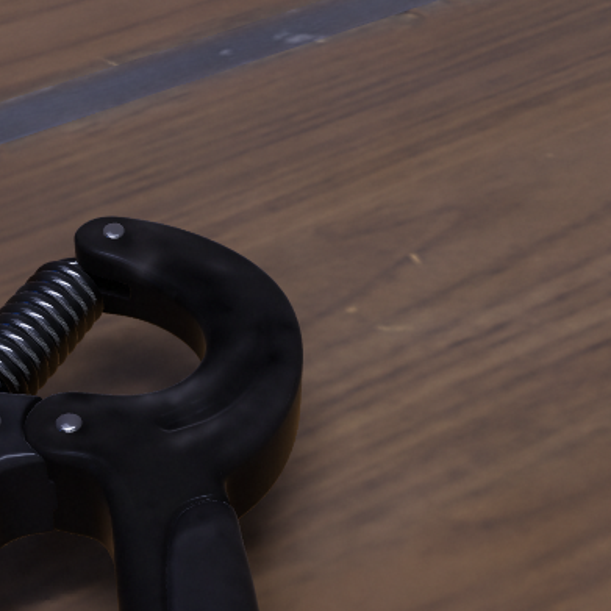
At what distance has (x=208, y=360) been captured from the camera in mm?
204

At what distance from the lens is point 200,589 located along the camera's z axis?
16.7cm

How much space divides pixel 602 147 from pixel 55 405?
0.175m

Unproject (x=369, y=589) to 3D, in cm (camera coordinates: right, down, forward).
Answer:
(1.1, 4.9, 22.2)

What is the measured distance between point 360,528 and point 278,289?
47 millimetres

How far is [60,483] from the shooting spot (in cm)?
18.9

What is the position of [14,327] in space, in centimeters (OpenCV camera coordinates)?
(-4.9, 0.4, 20.9)

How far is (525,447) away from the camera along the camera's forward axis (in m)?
0.245

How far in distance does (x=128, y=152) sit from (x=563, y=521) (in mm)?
142

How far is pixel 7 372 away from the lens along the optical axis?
203 mm

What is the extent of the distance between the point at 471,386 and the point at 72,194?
0.107 m

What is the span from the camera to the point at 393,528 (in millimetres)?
231

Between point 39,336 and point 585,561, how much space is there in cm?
10.3

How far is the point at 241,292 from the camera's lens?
21.7 cm

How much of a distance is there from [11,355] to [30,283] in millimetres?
17

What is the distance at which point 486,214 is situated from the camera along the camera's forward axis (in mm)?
295

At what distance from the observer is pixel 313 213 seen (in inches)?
11.60

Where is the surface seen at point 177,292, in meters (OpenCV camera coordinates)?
(-0.022, -0.002, 0.219)
